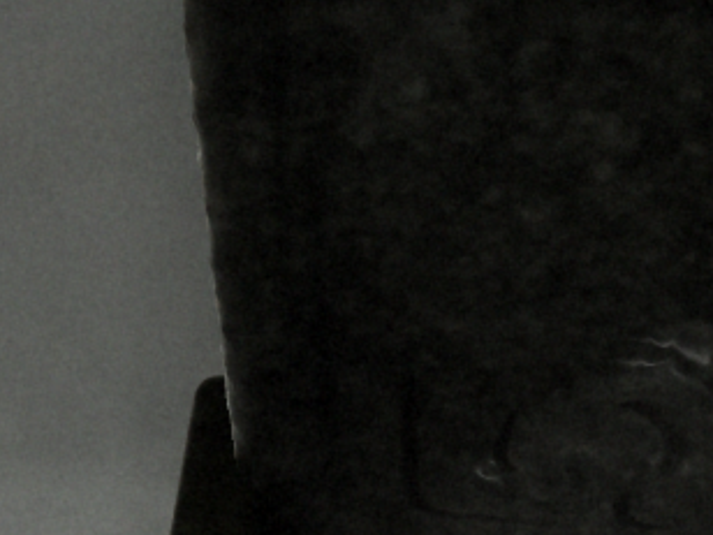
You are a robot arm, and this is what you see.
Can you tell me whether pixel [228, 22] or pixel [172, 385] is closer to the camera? pixel [228, 22]
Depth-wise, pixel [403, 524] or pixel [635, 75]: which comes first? pixel [635, 75]
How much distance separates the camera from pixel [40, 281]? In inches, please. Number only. 7.5
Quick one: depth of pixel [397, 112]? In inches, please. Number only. 4.5
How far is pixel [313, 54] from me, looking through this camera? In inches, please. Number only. 4.4
